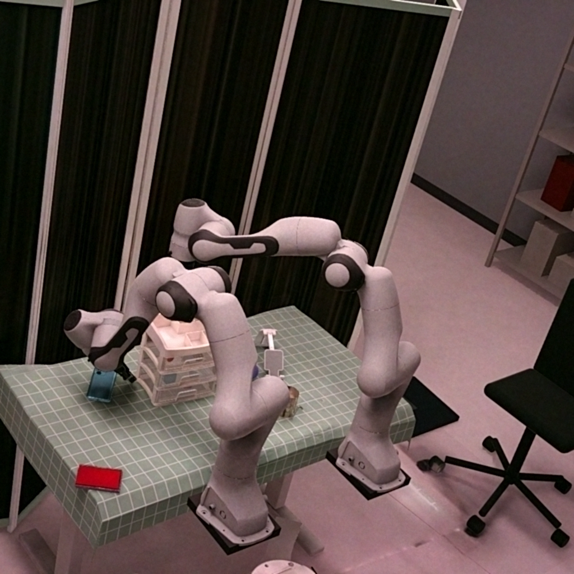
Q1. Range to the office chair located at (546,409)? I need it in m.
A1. 3.82 m.

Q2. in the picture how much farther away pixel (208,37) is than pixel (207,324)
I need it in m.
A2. 0.70 m.

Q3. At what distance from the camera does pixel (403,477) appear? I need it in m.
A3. 2.80 m.

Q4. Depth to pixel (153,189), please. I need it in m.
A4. 3.23 m.

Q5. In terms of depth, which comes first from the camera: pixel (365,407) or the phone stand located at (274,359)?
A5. Pixel (365,407).

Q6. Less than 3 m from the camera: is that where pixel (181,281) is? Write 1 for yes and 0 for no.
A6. 1

